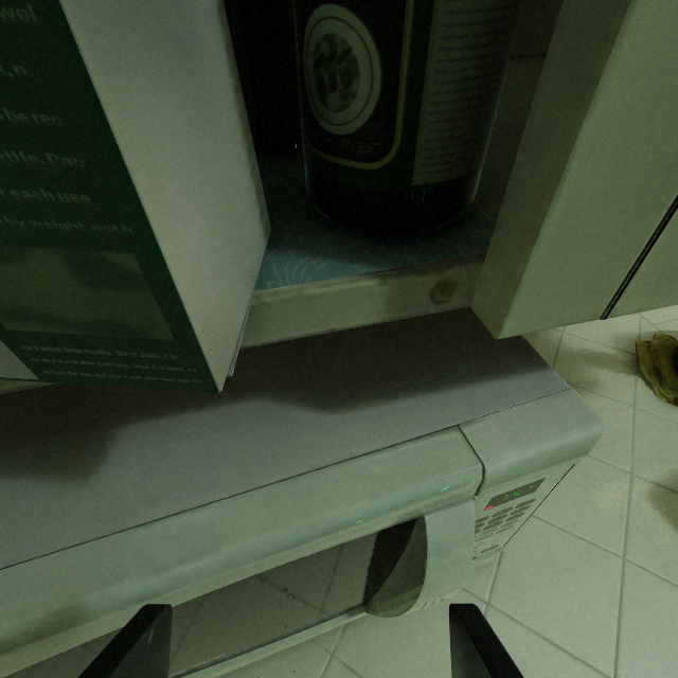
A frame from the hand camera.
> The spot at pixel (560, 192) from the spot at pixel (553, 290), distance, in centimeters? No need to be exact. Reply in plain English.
From the spot at pixel (560, 192) to the spot at pixel (553, 290) it is 4 cm.
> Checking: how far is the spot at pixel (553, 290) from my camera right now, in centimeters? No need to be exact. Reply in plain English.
The spot at pixel (553, 290) lies at roughly 13 cm from the camera.
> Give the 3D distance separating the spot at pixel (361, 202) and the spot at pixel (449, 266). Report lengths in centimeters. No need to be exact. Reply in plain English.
The real-world distance between the spot at pixel (361, 202) and the spot at pixel (449, 266) is approximately 4 cm.
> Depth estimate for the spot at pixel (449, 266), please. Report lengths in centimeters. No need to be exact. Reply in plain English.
The z-distance from the camera to the spot at pixel (449, 266) is 14 cm.
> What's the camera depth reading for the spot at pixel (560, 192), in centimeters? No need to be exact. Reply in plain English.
The camera sees the spot at pixel (560, 192) at a depth of 10 cm.
